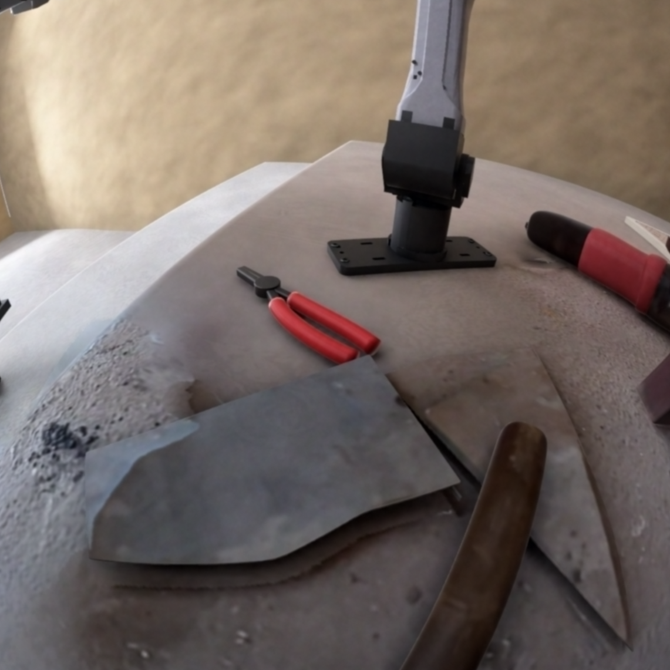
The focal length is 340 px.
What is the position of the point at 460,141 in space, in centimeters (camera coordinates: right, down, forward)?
(11.8, -17.9, 26.9)

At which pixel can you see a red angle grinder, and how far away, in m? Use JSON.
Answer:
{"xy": [661, 300], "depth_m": 0.285}

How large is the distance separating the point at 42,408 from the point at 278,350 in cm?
19.1

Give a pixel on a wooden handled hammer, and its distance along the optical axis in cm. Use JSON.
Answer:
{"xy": [464, 592], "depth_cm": 9.9}

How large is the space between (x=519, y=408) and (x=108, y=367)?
301 millimetres

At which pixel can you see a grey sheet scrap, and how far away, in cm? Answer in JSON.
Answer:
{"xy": [290, 465], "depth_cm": 15.6}

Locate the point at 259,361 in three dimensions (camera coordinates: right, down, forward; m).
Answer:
(-0.054, 0.019, 0.239)

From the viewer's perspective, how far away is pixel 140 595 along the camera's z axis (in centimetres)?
10.8

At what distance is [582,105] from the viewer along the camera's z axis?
0.952 metres

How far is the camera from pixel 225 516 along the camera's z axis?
13.2 centimetres

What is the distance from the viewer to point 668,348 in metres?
0.277

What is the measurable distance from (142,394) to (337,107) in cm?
144.6

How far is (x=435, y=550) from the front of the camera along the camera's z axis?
0.460 feet

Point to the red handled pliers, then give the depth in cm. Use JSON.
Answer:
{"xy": [369, 342], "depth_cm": 24.0}

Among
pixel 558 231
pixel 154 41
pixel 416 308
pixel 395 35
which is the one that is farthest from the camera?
pixel 154 41

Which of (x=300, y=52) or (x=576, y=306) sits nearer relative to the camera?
(x=576, y=306)

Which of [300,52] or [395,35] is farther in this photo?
[300,52]

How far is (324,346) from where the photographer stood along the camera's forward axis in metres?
0.236

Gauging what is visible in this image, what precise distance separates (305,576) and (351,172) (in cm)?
78.5

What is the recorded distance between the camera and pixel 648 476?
15.9cm

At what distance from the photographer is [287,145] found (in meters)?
1.380
